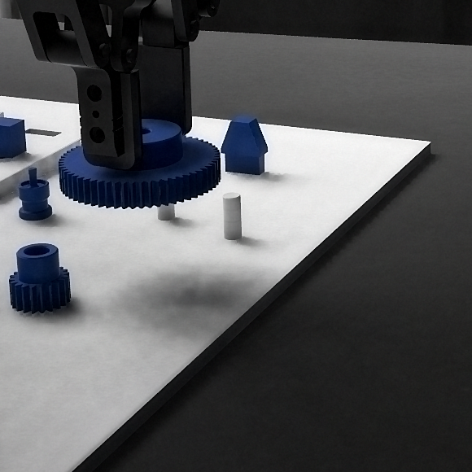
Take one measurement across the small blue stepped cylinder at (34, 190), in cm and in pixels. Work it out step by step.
Real size ≈ 2.3 cm
Endpoints: (34, 167), (35, 220)
Apparent size = √((35 − 34)² + (220 − 167)²) = 53 px
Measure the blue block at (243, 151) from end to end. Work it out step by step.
Real size ≈ 2.8 cm
Endpoints: (241, 173), (247, 117)
Apparent size = √((247 − 241)² + (173 − 117)²) = 56 px
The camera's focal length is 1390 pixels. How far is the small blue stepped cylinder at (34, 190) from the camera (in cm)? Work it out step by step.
Depth = focal length × real size ÷ apparent size = 1390 × 2.3 ÷ 53 = 60.3 cm
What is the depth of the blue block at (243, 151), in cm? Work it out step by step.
Depth = focal length × real size ÷ apparent size = 1390 × 2.8 ÷ 56 = 69.5 cm
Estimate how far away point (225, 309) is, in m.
0.52
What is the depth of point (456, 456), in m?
0.43
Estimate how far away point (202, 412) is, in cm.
46.0
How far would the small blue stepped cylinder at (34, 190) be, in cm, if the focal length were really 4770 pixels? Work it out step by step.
Depth = focal length × real size ÷ apparent size = 4770 × 2.3 ÷ 53 = 207.0 cm
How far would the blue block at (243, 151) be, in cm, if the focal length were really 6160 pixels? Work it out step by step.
Depth = focal length × real size ÷ apparent size = 6160 × 2.8 ÷ 56 = 308.0 cm
